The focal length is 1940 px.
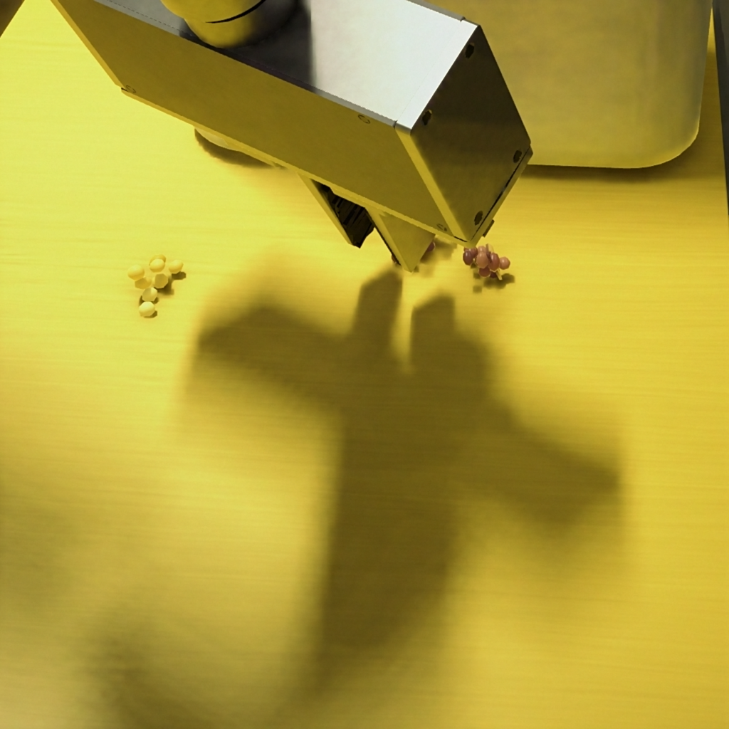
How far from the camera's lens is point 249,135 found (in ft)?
2.316

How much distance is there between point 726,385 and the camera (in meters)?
0.771

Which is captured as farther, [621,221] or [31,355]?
[621,221]

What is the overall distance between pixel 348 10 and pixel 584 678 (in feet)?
0.786

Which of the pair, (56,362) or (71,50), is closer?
(56,362)

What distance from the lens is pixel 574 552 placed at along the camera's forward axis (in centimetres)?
70.8

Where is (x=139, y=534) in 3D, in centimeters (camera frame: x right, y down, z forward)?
(-8.3, 6.3, 71.7)

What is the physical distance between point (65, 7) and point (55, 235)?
0.170 meters

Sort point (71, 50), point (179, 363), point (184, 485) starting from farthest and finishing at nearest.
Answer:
point (71, 50), point (179, 363), point (184, 485)

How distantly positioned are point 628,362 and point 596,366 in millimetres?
13

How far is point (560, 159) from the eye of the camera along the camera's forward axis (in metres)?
0.861

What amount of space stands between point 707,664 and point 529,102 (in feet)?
0.922

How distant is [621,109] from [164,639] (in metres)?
0.318

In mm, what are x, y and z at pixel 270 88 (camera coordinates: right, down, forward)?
(-31, -92, 645)

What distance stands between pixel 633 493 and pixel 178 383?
0.611ft

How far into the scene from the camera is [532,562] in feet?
2.312

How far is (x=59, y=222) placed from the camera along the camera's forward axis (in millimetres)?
851

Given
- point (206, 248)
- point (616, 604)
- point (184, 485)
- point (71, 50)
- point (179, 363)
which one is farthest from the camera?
point (71, 50)

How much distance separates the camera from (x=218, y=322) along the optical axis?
80.2 cm

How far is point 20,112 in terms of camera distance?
91.1 cm

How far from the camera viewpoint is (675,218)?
0.848 meters

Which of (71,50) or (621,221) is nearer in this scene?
(621,221)

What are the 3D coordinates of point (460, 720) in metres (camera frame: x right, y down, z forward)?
(0.032, 0.120, 0.654)
